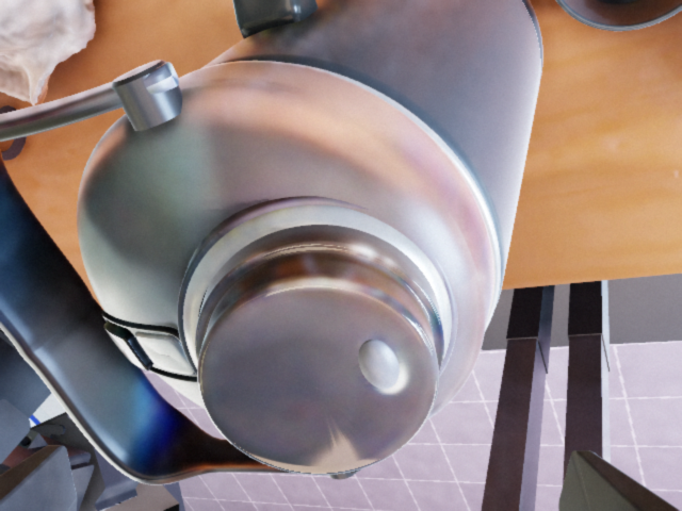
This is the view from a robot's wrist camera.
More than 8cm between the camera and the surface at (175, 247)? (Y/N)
Y
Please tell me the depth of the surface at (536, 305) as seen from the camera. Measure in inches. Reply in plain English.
In camera coordinates, the surface at (536, 305) has a depth of 40.4in.
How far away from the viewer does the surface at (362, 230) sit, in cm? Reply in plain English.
The surface at (362, 230) has a depth from the camera of 14.5cm.
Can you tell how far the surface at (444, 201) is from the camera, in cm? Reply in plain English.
Looking through the camera, the surface at (444, 201) is about 15.3cm away.
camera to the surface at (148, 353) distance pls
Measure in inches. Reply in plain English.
The camera is separated from the surface at (148, 353) by 7.6in.
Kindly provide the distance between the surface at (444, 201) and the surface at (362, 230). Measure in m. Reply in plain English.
The distance from the surface at (444, 201) to the surface at (362, 230) is 0.023m.
